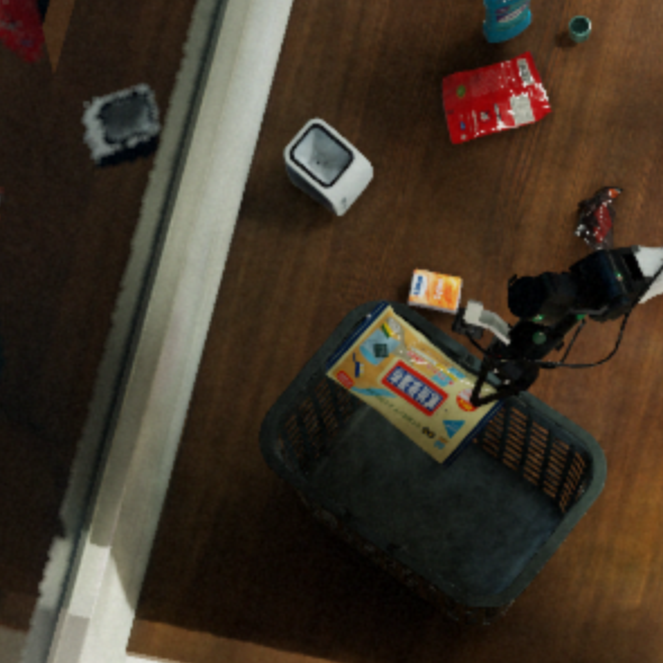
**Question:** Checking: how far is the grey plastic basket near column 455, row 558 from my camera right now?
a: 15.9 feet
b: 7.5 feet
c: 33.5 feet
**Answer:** a

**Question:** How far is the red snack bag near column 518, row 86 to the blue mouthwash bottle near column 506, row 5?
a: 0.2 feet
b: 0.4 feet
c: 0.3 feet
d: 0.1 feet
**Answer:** b

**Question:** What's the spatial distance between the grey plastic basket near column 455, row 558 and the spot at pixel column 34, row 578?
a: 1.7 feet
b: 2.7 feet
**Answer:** b

